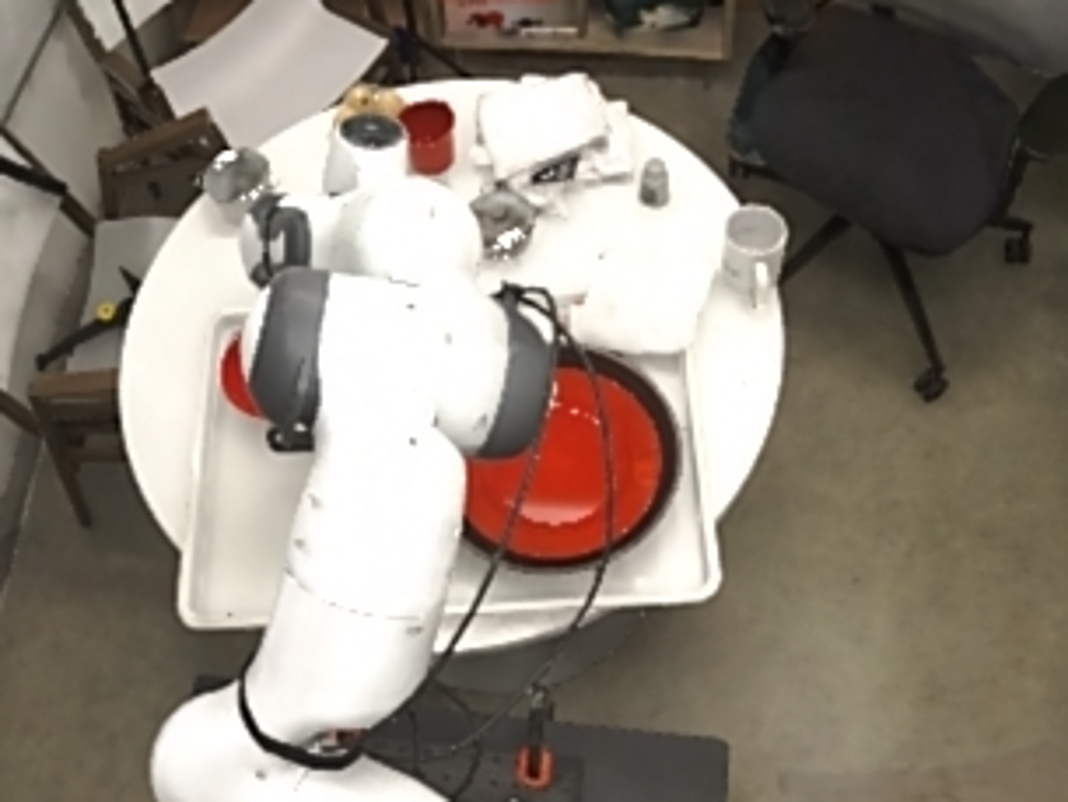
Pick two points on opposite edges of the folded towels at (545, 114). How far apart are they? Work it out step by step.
Physical span ≈ 17.0 cm
Opposite edges: (483, 139), (594, 95)
Span in the image = √((594 - 483)² + (139 - 95)²) = 119 px
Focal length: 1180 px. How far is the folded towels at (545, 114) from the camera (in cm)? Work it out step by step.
Distance = focal length × physical span / span in the image = 1180 × 17.0 / 119 = 168.6 cm
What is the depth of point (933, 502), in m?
2.248
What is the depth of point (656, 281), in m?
1.534
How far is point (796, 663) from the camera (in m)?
2.082
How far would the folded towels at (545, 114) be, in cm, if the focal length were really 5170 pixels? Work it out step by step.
Distance = focal length × physical span / span in the image = 5170 × 17.0 / 119 = 738.6 cm
